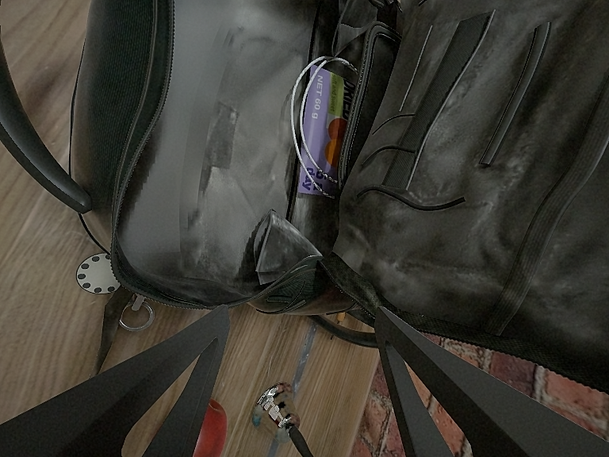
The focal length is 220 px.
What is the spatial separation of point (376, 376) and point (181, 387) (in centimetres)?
46.9

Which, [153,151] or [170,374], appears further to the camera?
[153,151]

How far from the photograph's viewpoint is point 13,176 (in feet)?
0.58

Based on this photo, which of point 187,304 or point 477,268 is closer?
point 477,268

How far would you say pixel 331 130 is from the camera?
0.834 ft

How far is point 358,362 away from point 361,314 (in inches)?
6.07

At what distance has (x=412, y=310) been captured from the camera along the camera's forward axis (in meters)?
0.16

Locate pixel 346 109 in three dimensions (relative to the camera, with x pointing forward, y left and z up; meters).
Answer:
(0.265, -0.051, 0.142)

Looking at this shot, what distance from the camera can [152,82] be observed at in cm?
13.8

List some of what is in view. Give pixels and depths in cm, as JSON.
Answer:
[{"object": "silver hand bell", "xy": [275, 409], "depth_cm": 33.1}]

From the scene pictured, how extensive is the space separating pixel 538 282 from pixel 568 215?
3.5 centimetres

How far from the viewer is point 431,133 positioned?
158 mm

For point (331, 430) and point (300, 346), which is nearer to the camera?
point (300, 346)

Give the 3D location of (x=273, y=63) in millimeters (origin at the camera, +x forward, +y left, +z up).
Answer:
(238, 34, 177)

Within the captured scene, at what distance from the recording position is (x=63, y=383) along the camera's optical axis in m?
0.21

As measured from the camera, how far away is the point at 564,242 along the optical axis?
10.8 centimetres

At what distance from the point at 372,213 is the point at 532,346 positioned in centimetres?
11.8

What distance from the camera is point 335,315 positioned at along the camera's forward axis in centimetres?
42.8
